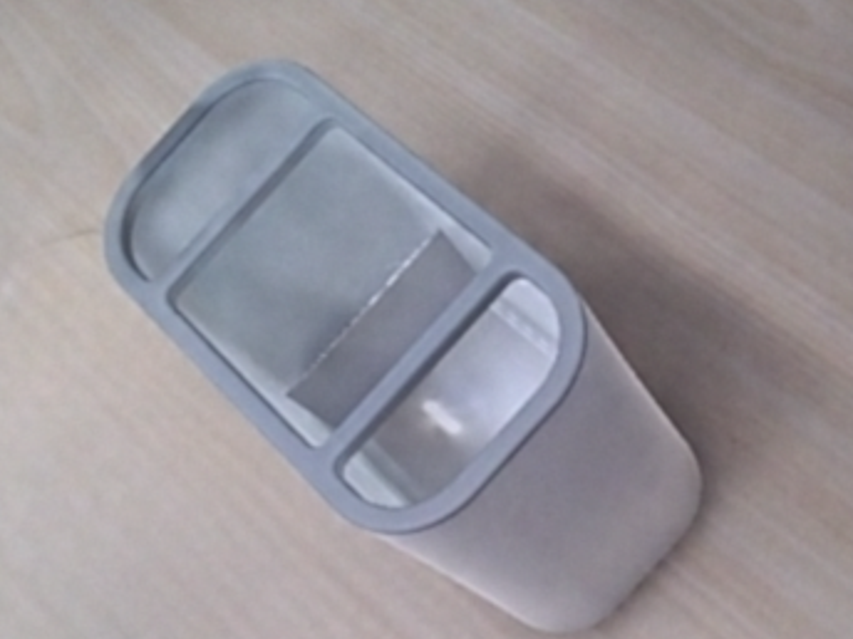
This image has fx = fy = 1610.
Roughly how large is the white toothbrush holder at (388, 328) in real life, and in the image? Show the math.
Actual span: about 18.0 cm
Opposite edges: (166, 133), (648, 571)
Span in the image = sqrt((648 - 166)^2 + (571 - 133)^2) = 651 px
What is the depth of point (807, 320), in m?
0.47
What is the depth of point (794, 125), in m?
0.49
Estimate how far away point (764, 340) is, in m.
0.47
